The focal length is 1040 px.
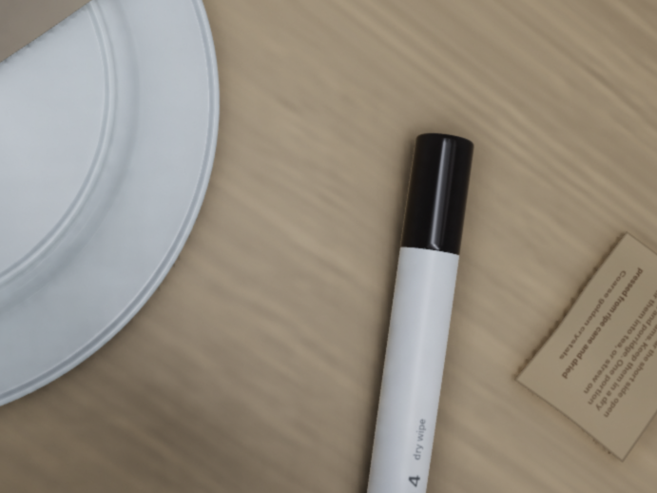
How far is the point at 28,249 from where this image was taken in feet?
0.960

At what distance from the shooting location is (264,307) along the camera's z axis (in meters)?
0.318

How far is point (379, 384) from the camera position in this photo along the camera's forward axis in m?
0.324

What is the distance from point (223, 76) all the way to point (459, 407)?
0.415 ft

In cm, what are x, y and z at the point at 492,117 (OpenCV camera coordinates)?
(5.3, -4.2, 33.5)

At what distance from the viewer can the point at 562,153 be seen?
339 millimetres

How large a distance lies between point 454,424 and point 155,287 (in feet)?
0.336

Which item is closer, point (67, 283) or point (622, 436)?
point (67, 283)

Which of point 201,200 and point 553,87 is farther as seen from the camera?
point 553,87

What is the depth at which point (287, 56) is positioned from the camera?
322 mm

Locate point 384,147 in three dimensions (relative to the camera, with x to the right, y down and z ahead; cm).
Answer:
(1.8, -3.1, 32.7)

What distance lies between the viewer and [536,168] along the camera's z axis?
1.106 ft

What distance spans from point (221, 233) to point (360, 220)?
44mm

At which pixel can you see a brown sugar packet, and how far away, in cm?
(646,330), 33.9 cm

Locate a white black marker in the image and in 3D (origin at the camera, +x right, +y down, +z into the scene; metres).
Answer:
(413, 294), at (0.025, 0.014, 0.310)

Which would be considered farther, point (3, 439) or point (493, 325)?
point (493, 325)

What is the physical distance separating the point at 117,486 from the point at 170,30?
135 mm

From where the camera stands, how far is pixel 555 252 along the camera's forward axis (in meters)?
0.337

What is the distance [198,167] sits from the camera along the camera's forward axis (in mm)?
313
